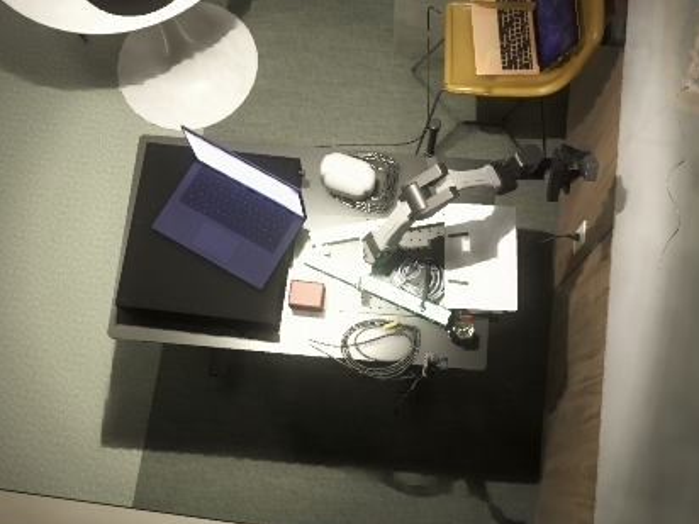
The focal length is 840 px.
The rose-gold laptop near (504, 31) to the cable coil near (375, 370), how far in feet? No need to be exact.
4 ft
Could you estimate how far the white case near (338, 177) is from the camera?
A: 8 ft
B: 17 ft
A
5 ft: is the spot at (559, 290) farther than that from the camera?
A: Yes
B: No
A
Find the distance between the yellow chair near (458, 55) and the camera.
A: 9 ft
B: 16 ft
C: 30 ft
A
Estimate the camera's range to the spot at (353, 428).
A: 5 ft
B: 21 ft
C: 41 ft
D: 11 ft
D
